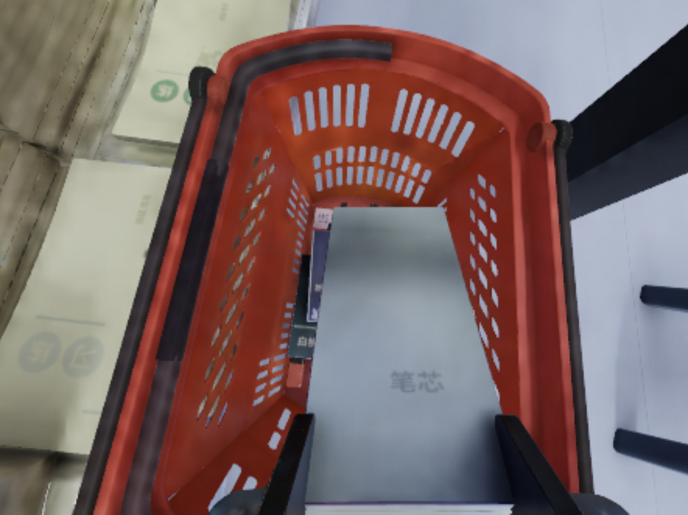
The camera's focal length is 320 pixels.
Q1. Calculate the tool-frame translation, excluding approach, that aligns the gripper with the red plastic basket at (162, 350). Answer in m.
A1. left: 0.161 meters, down: 0.025 meters

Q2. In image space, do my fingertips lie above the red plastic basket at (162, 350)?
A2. no

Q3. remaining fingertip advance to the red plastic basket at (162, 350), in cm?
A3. 11.0 centimeters

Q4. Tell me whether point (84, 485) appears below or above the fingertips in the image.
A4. below

